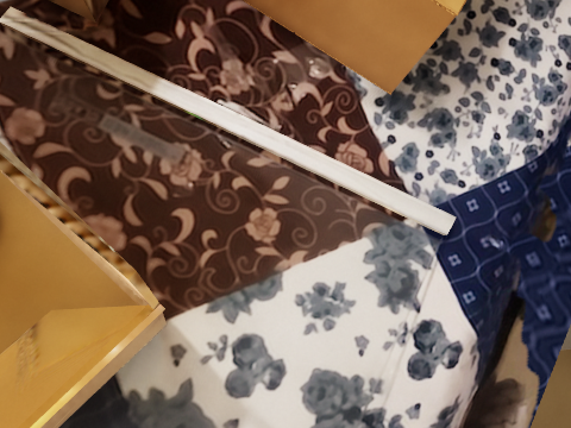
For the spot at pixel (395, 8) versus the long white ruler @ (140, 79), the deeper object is the long white ruler @ (140, 79).
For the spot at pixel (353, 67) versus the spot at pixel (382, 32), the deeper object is the spot at pixel (353, 67).
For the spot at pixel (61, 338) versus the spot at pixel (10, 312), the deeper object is the spot at pixel (10, 312).
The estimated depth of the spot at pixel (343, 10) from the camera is 0.315 metres.
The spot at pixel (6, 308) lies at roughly 0.353 metres from the camera.
